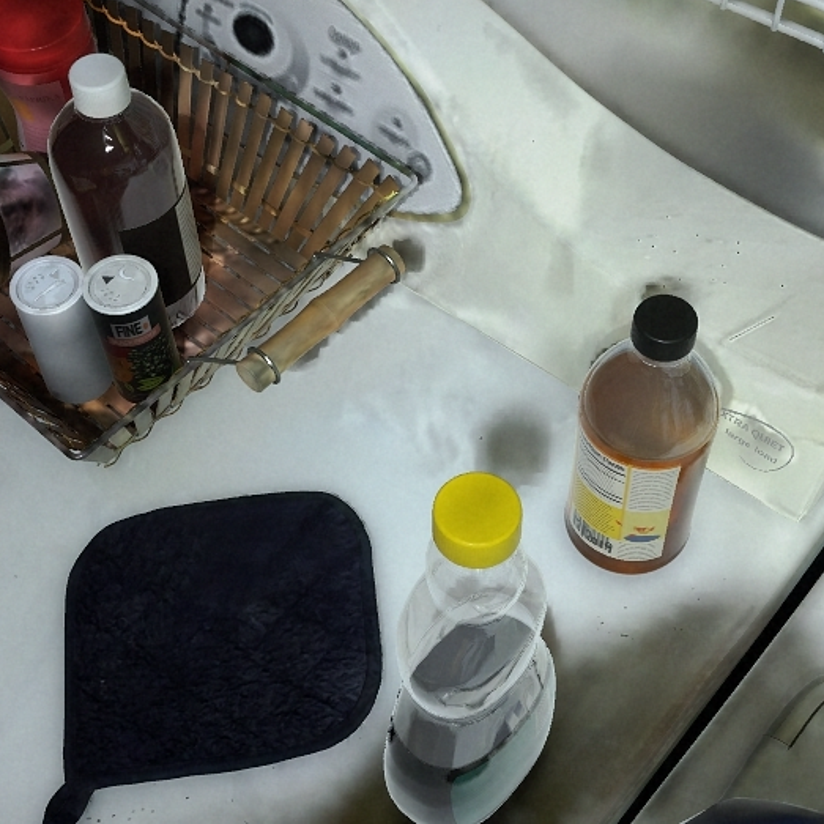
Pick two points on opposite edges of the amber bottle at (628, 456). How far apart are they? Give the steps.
Physical size ≈ 6.6 cm
Edge pixels: (573, 446), (703, 471)
Apparent size = √((703 - 573)² + (471 - 446)²) = 132 px
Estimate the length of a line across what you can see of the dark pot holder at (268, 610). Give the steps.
Physical size ≈ 16.7 cm
Edge pixels: (64, 673), (379, 628)
Apparent size = √((379 - 64)² + (673 - 628)²) = 318 px
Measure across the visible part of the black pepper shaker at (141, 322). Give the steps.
Physical size ≈ 4.0 cm
Edge pixels: (99, 338), (166, 314)
Apparent size = √((166 - 99)² + (338 - 314)²) = 71 px
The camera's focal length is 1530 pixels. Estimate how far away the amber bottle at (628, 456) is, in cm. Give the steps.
Depth = focal length · physical size / apparent size = 1530 · 6.6 / 132 = 76.5 cm
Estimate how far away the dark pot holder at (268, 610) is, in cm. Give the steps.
Depth = focal length · physical size / apparent size = 1530 · 16.7 / 318 = 80.3 cm
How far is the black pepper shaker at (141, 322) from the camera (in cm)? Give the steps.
Depth = focal length · physical size / apparent size = 1530 · 4.0 / 71 = 86.2 cm
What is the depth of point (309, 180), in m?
0.940
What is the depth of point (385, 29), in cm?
90.2
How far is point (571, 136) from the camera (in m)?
0.912
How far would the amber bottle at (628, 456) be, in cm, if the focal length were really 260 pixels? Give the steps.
Depth = focal length · physical size / apparent size = 260 · 6.6 / 132 = 13.0 cm
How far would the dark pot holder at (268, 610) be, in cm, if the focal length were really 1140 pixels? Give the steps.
Depth = focal length · physical size / apparent size = 1140 · 16.7 / 318 = 59.9 cm
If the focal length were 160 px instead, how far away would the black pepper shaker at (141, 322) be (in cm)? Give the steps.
Depth = focal length · physical size / apparent size = 160 · 4.0 / 71 = 9.0 cm
